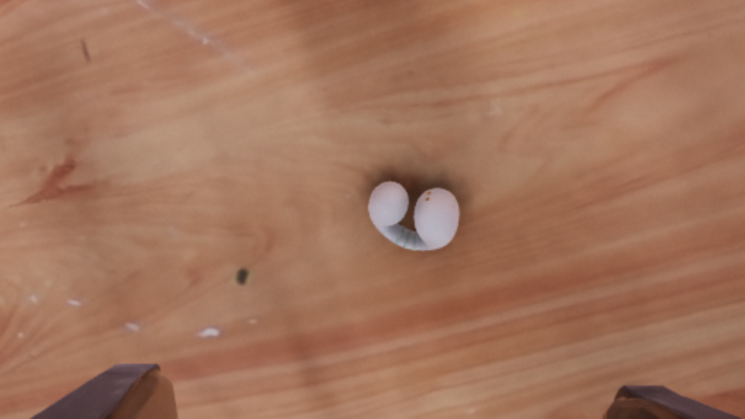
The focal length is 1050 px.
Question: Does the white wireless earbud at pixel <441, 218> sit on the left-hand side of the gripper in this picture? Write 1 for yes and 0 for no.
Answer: 0

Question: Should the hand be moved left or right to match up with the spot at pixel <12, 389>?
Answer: left

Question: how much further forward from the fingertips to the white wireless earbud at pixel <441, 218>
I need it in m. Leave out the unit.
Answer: 0.155

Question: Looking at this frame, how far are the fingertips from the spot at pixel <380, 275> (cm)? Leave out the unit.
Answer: 23.3

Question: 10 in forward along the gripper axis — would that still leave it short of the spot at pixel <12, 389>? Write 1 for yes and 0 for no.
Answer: 0

